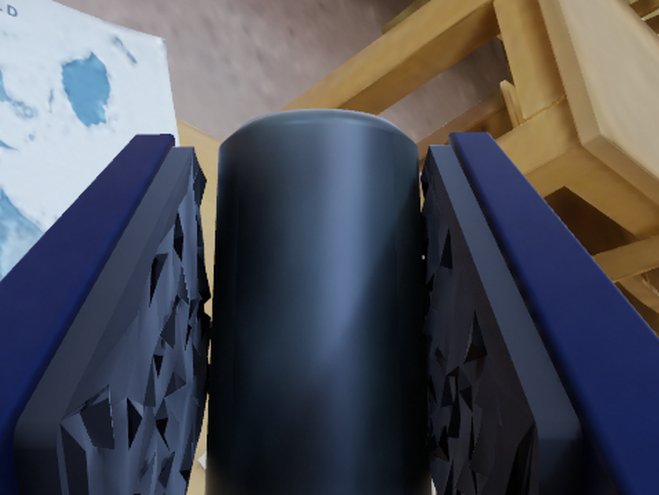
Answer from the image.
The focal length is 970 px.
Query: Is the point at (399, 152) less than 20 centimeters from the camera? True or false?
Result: true
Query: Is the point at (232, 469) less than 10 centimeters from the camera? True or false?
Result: true
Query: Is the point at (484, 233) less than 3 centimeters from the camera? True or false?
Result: false
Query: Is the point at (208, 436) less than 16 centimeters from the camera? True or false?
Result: true
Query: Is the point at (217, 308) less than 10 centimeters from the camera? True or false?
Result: true
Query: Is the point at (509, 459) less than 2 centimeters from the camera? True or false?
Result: false
